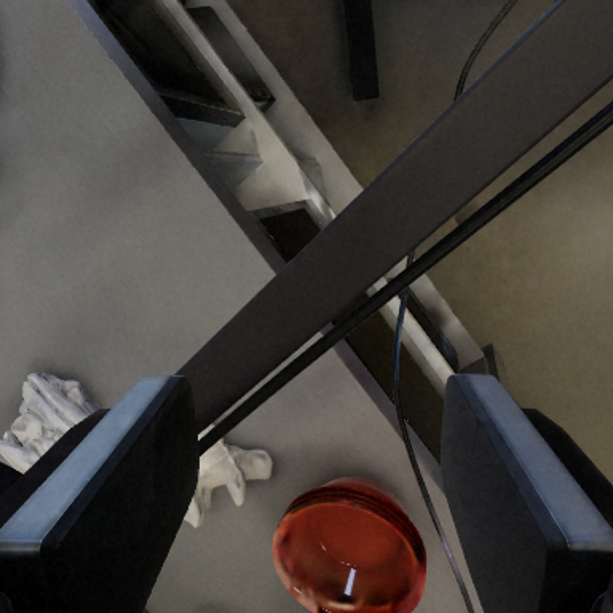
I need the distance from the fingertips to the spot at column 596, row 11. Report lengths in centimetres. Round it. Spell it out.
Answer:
Ten centimetres.
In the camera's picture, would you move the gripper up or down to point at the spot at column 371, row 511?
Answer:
Down.
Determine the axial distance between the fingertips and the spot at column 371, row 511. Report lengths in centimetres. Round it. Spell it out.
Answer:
Twenty-eight centimetres.
